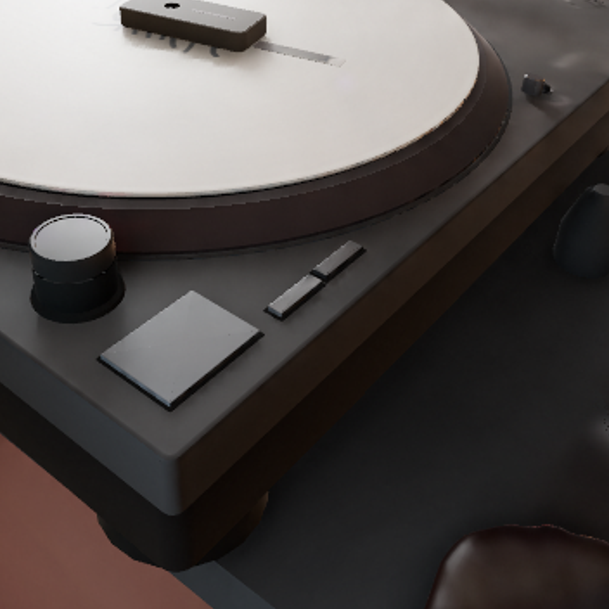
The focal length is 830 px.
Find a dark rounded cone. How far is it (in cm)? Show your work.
Pixel: (592, 220)
Edge pixels: (577, 274), (607, 185)
Size in the image = sqrt((607 - 577)^2 + (274 - 185)^2) = 94 px
True size ≈ 4.9 cm
Distance from the camera = focal length * true size / size in the image = 830 * 4.9 / 94 = 43.3 cm
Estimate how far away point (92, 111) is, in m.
0.34
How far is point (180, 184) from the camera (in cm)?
29.4
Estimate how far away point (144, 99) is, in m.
0.35
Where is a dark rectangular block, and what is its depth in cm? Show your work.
Pixel: (147, 4)
Edge pixels: (119, 5), (264, 35)
Size in the image = sqrt((264 - 119)^2 + (35 - 5)^2) = 148 px
True size ≈ 7.2 cm
Distance from the camera = focal length * true size / size in the image = 830 * 7.2 / 148 = 40.4 cm
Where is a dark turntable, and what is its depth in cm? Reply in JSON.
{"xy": [211, 310], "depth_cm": 25.9}
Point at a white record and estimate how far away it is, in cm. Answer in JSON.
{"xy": [32, 44], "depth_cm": 38.8}
